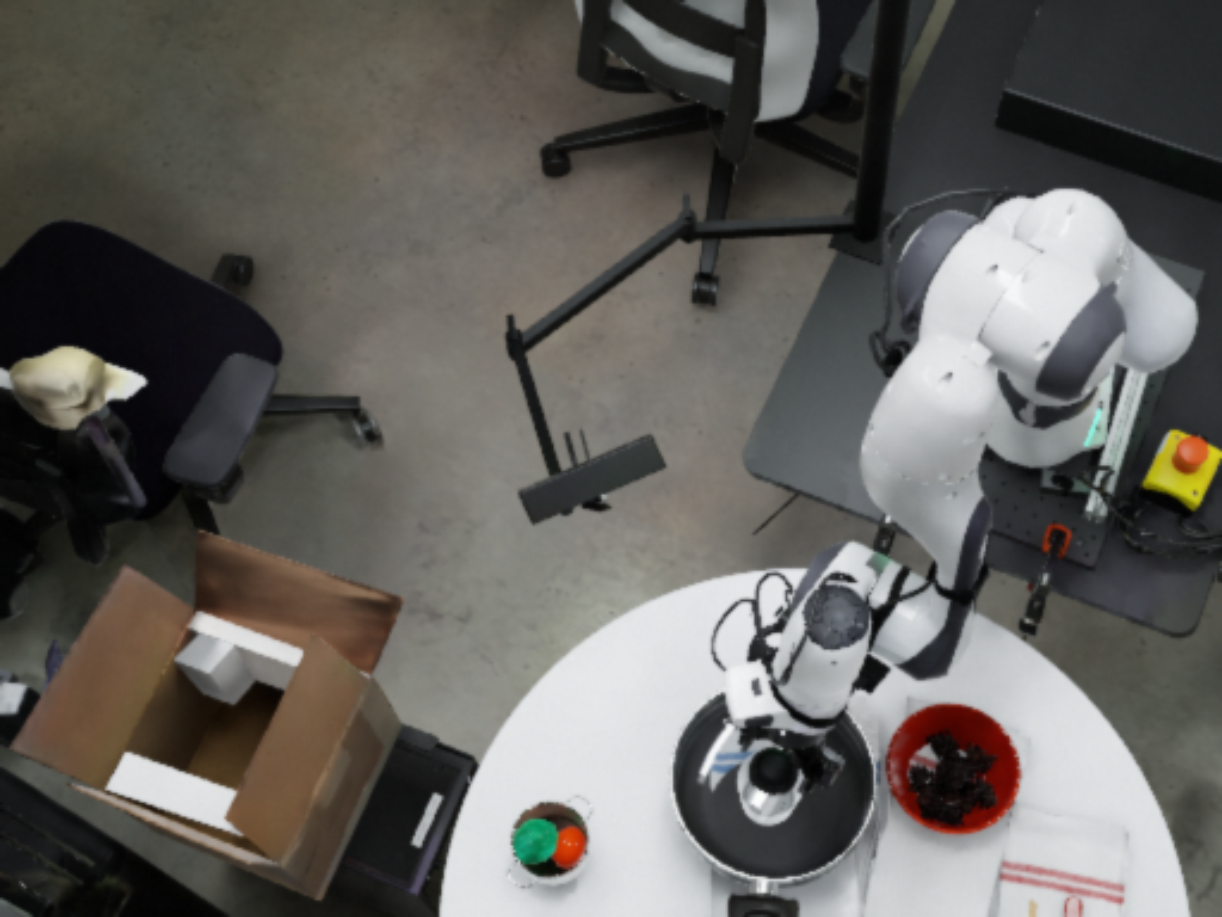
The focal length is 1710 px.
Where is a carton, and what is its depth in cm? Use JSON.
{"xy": [237, 693], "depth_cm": 229.2}
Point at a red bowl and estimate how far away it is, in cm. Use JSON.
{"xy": [977, 731], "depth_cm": 212.5}
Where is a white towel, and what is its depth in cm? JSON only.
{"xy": [1072, 856], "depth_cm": 207.9}
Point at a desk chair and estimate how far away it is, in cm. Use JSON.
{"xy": [99, 376], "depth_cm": 230.9}
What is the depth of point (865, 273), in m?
2.31
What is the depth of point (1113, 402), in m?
2.19
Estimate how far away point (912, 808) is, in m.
2.09
